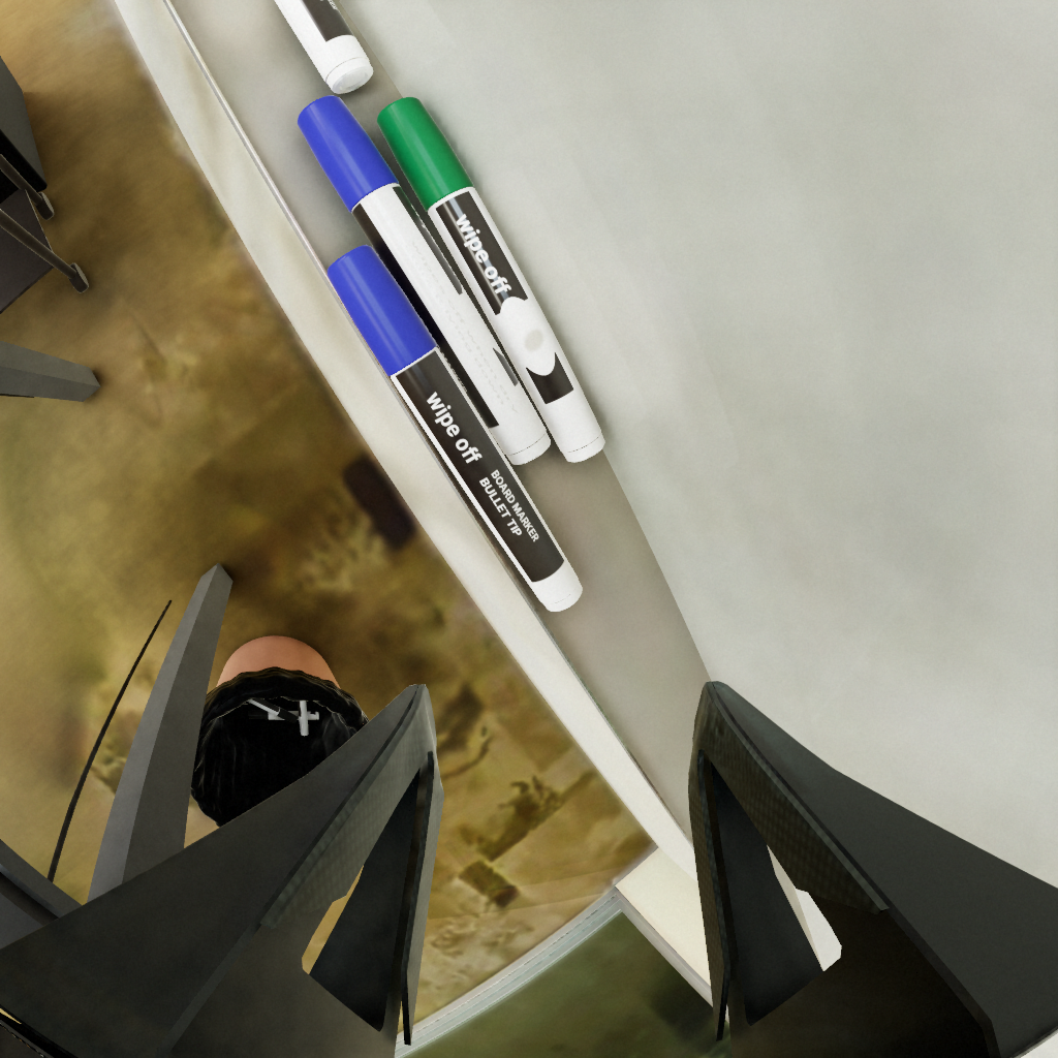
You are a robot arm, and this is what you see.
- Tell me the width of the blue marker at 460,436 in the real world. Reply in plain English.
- Approximately 0.017m.
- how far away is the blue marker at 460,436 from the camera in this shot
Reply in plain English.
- It's about 0.163m away.
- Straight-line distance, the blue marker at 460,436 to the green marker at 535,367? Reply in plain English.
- Straight line: 0.035m.
